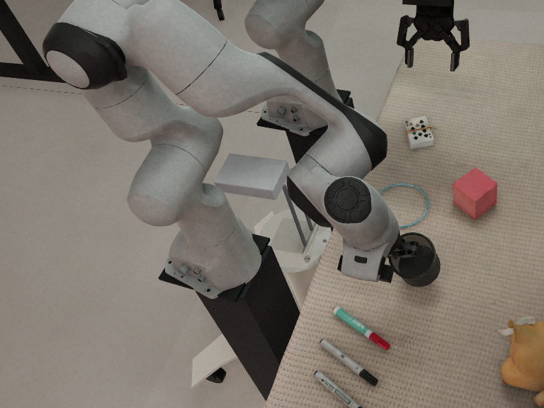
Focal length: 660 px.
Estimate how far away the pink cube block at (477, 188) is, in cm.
147.3
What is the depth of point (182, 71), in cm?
90.6
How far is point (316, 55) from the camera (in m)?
1.568
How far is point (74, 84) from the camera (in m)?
0.933
